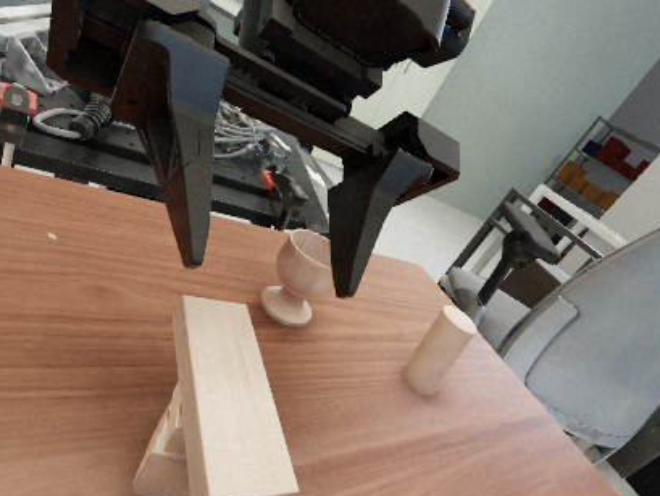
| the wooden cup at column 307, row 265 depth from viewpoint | 272 mm |
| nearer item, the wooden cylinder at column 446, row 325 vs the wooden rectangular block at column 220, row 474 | The wooden rectangular block |
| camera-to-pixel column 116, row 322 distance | 228 mm |
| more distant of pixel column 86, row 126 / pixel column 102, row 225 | Pixel column 86, row 126 |
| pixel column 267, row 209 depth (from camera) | 525 mm |
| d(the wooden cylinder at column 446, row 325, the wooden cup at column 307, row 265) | 113 mm |
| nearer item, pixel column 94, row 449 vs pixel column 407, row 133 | Pixel column 94, row 449 |
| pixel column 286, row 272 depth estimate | 279 mm |
